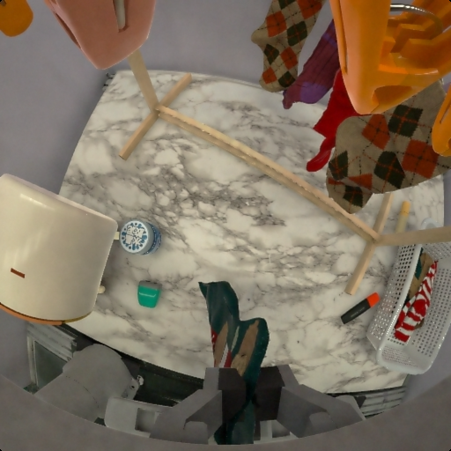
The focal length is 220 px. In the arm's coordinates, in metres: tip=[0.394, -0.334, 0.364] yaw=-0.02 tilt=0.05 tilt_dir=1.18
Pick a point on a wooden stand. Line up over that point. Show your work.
Wooden stand: pixel (217, 140)
Going straight down, the gripper lands at: (226, 276)
Offset right in the image ≈ -0.021 m
Offset up in the image ≈ 0.285 m
Image right, in the arm's axes = (cos(yaw), sin(yaw)) = (cos(-0.02), sin(-0.02)) = (1.000, -0.020)
Image up, in the arm's axes = (-sin(yaw), cos(yaw)) = (0.020, 1.000)
Move = offset right × image right + offset up × image up = -0.021 × (1.000, -0.020) + 0.285 × (0.020, 1.000) = (-0.015, 0.285) m
Target = tip + move = (0.394, -0.334) + (-0.015, 0.285) = (0.379, -0.049) m
Distance to move = √((-0.015)² + 0.285²) = 0.285 m
Lined up before the move (within 0.02 m)? 0.285 ≥ 0.02, so no
